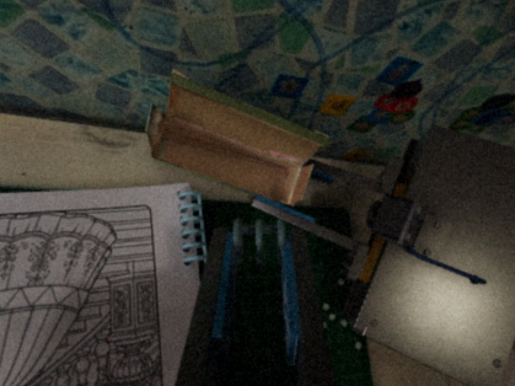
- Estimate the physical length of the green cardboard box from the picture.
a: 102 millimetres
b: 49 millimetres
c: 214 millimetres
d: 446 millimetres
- a: 102 millimetres
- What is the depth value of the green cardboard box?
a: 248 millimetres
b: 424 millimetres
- a: 248 millimetres
